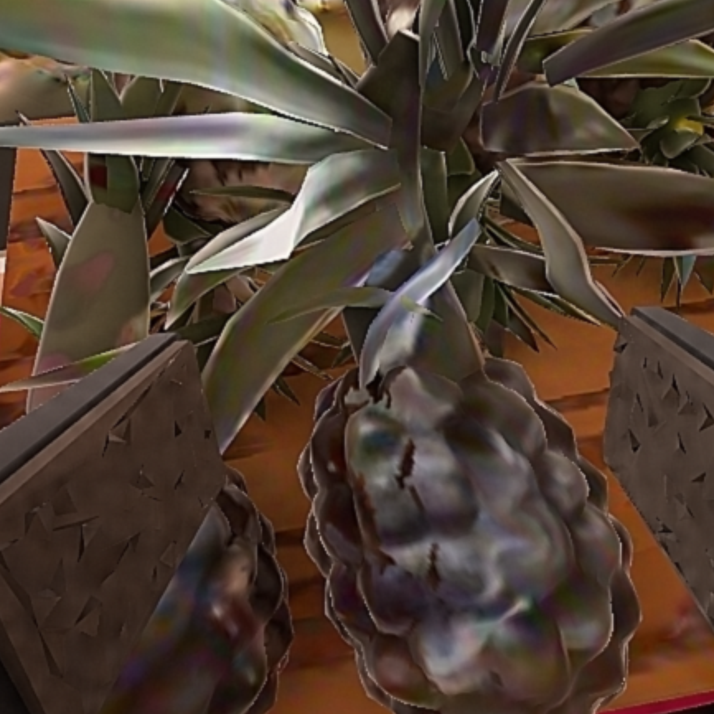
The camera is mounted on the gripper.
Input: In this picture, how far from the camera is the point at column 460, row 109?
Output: About 116 mm
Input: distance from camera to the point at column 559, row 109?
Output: About 119 mm
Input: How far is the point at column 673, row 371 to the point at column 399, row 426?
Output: About 60 mm
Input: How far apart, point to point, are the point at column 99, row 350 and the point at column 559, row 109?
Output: About 131 mm
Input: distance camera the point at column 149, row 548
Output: About 63 mm
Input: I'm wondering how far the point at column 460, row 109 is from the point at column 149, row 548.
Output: About 103 mm
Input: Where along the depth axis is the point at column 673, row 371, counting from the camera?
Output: About 58 mm
